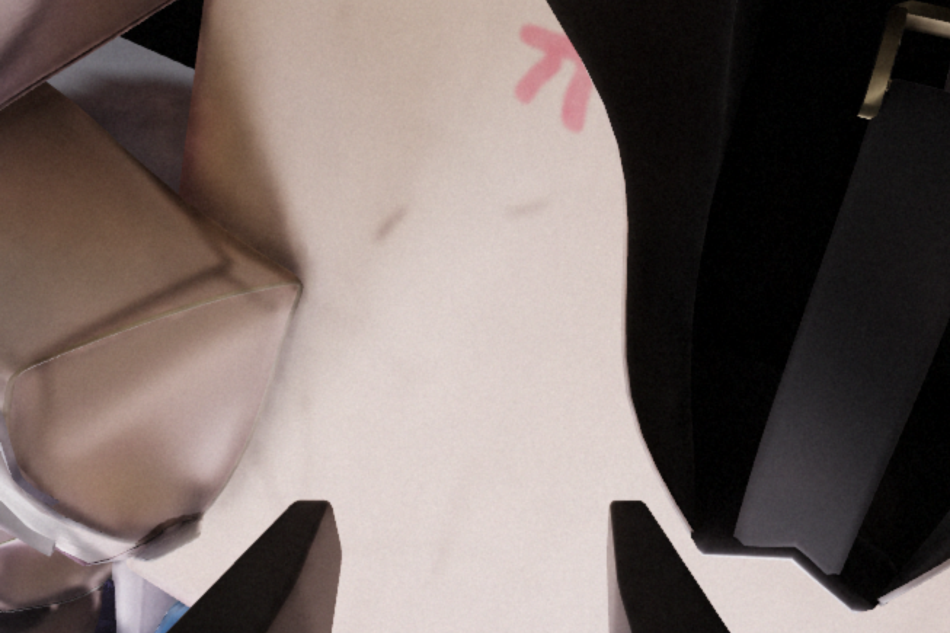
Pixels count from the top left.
Distance from the fingertips to the surface at (217, 245): 28.8cm.
The lateral move that lines the hand up with the surface at (923, 579) is 8.6cm right.
The side-to-side move that centers the gripper on the surface at (12, 22) is 16.2cm left.
Projected onto the approach axis, the distance from the fingertips to the surface at (12, 22) comes to 21.4cm.
